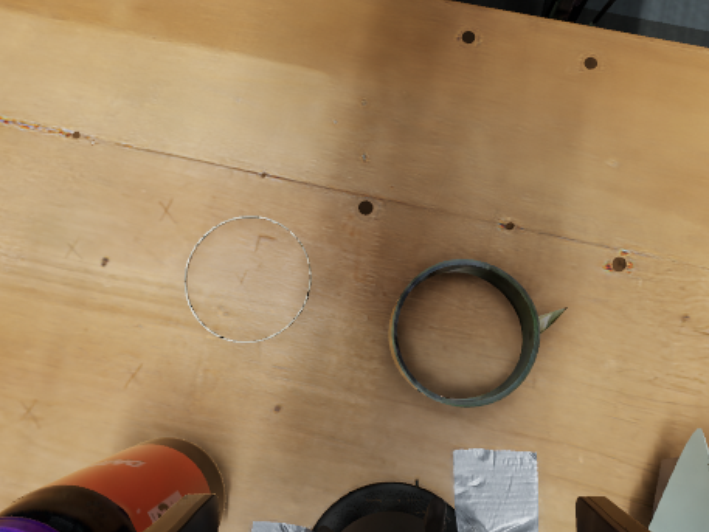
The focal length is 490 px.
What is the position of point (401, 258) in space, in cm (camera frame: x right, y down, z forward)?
(3.0, -0.5, 30.4)

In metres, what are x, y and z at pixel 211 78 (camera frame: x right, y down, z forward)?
(-0.093, -0.124, 0.333)

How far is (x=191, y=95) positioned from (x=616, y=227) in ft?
0.935

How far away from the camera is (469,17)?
320 millimetres

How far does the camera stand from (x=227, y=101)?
1.081 ft

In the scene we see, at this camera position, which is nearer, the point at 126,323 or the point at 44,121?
the point at 126,323

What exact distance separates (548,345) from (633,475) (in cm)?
8.7

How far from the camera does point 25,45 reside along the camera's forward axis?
34.9 cm

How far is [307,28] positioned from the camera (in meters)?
0.331

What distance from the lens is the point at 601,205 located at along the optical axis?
11.65 inches

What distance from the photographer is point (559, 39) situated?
1.024 feet

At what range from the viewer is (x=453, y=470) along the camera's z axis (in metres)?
0.285

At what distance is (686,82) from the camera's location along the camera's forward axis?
0.300 meters

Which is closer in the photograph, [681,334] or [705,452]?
[705,452]

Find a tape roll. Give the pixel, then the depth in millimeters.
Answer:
[518,301], 280 millimeters

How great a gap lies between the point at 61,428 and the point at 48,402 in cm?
1.8

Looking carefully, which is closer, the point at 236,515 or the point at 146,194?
the point at 236,515

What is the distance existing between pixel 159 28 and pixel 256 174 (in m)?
0.124
